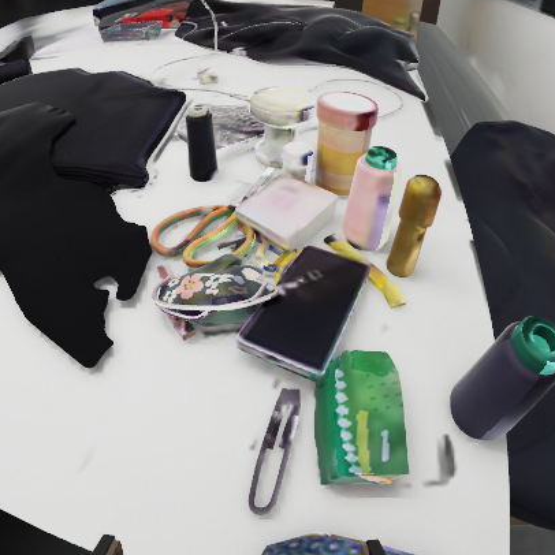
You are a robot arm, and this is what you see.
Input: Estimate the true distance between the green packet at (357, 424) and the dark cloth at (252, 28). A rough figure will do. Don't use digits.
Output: one hundred eleven centimetres
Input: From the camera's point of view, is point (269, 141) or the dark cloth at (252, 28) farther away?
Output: the dark cloth at (252, 28)
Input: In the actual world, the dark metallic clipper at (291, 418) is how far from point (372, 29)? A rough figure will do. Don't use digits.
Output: one hundred nine centimetres
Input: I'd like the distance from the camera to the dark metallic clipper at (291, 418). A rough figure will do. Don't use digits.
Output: thirty-one centimetres
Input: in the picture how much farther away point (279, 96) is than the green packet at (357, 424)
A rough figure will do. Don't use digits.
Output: twenty-five centimetres
